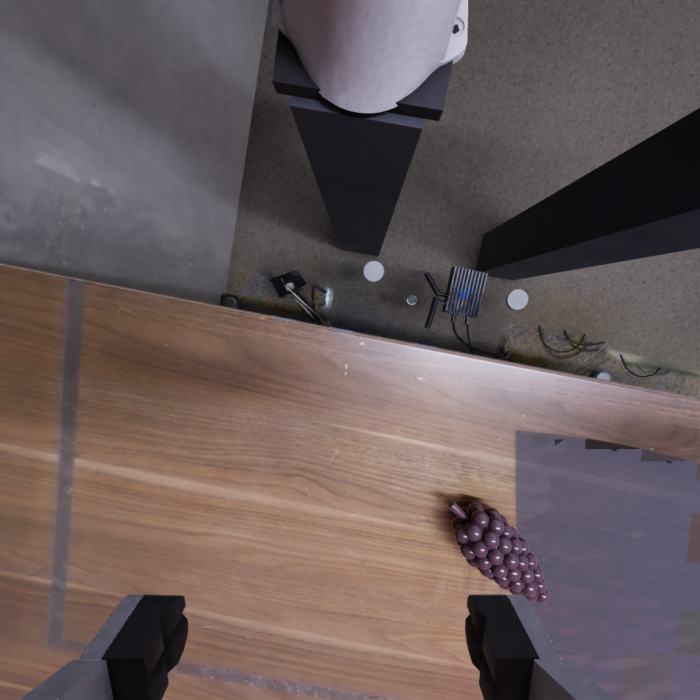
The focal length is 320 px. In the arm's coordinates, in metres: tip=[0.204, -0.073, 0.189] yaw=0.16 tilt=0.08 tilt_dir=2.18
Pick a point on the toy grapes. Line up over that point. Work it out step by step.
Toy grapes: pixel (493, 555)
Going straight down, the gripper lands at: (352, 381)
Error right in the picture ≈ 0.145 m
Error up in the picture ≈ -0.165 m
Picture right, in the arm's axes = (cos(yaw), sin(yaw)) = (cos(0.16), sin(0.16)) = (0.987, 0.159)
Picture up, in the arm's axes = (-sin(yaw), cos(yaw)) = (-0.159, 0.987)
Move = error right × picture right + error up × picture up = 0.145 × (0.987, 0.159) + (-0.165) × (-0.159, 0.987) = (0.169, -0.140) m
New position = tip + move = (0.204, -0.073) + (0.169, -0.140) = (0.373, -0.213) m
Length of the move = √(0.169² + (-0.140)²) = 0.219 m
Lined up already (within 0.02 m)? 0.219 ≥ 0.02, so no
